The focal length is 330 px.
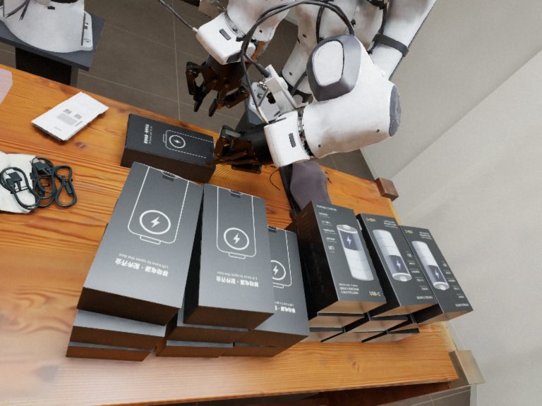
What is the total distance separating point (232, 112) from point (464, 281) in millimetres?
1817

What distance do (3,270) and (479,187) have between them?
2226 mm

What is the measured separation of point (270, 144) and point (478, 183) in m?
1.952

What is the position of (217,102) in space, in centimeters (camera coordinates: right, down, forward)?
(-11.2, -21.1, 68.1)

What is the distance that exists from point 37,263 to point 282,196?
52.4 cm

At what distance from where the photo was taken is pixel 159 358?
476 millimetres

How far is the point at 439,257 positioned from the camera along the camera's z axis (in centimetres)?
67.1

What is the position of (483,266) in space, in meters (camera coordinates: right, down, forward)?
(1.226, 0.369, 1.881)

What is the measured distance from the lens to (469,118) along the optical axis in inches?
74.23

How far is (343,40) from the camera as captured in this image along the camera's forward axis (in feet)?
1.535

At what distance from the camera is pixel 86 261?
505 millimetres

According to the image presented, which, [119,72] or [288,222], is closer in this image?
[288,222]

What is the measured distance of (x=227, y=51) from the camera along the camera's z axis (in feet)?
1.689

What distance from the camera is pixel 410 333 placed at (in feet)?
2.310

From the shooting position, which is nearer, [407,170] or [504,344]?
[504,344]

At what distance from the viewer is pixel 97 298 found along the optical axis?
334 mm

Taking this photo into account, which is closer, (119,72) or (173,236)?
(173,236)
